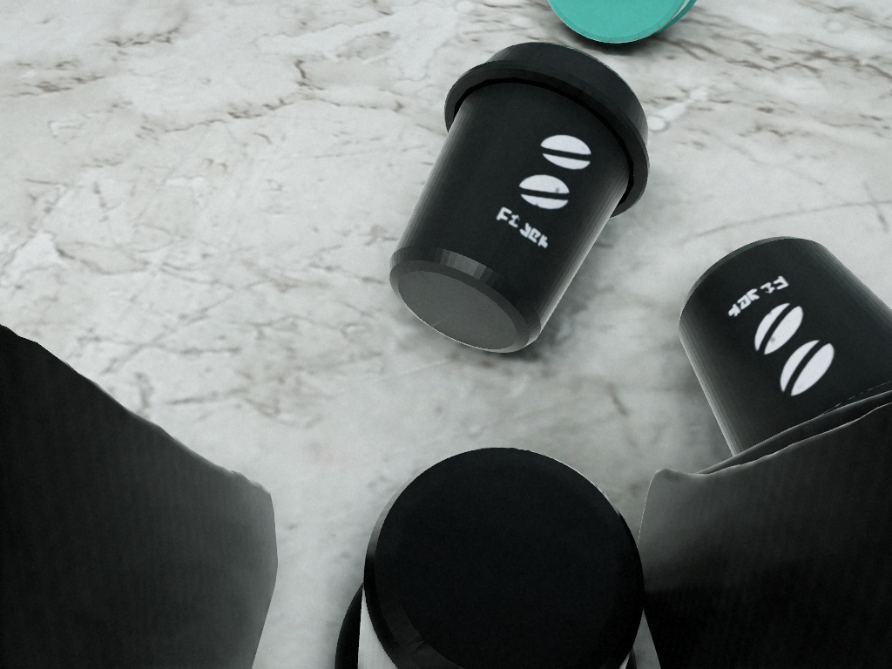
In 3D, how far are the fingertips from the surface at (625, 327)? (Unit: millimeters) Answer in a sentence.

The surface at (625, 327) sits 59 mm from the gripper's fingertips.

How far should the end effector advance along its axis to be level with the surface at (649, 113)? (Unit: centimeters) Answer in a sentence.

Measured along the approach axis, the fingertips are short of the surface at (649, 113) by 10 cm.

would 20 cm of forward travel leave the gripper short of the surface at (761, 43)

no

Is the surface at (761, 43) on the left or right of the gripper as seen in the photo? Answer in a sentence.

The side of the gripper that the surface at (761, 43) is on is the right.

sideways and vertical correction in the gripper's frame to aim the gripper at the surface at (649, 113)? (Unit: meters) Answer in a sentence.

The in-plane displacement from the gripper axis to the surface at (649, 113) amounts to 0.04 m to the right and 0.02 m up.

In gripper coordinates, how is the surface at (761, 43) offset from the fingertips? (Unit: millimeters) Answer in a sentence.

Using the gripper's own axes, the move from the fingertips to the surface at (761, 43) is 68 mm to the right, 29 mm up and 120 mm forward.

